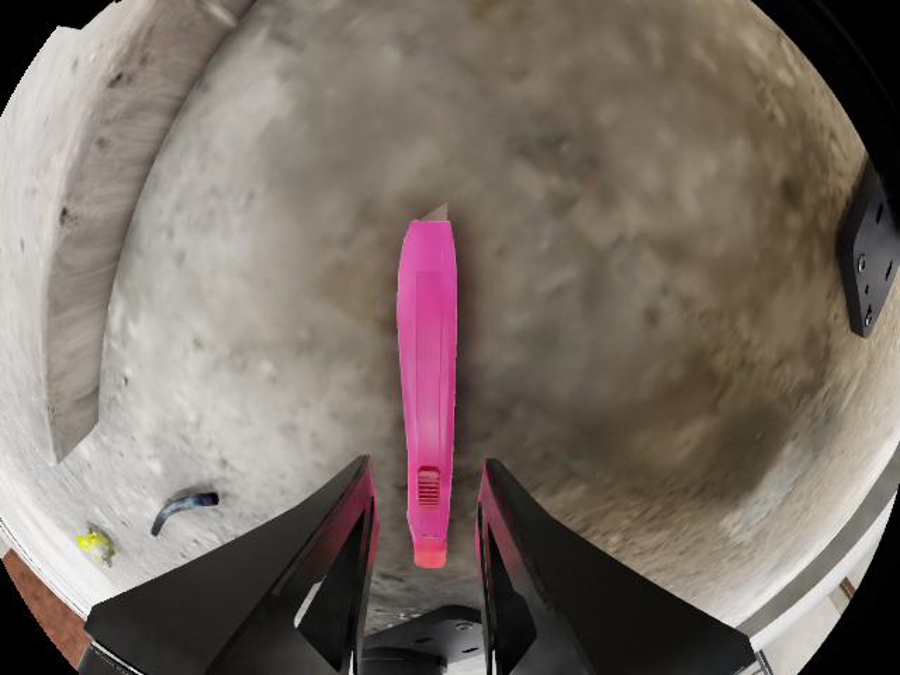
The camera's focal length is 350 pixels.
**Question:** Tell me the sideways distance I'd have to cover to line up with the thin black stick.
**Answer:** Left: 6.1 inches.

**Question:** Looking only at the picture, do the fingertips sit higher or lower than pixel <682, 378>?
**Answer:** Lower.

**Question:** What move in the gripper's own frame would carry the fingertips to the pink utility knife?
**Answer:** Right: 0.0 inches, up: 0.4 inches, forward: 0.4 inches.

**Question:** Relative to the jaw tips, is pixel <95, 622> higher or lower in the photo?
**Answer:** Lower.

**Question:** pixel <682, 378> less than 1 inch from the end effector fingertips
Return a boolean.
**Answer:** False

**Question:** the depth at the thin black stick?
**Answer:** 5.0 inches.

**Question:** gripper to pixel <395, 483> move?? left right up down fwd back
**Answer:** Left: 0.5 inches, down: 0.8 inches, forward: 0.6 inches.

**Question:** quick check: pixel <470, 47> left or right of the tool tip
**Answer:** Right.

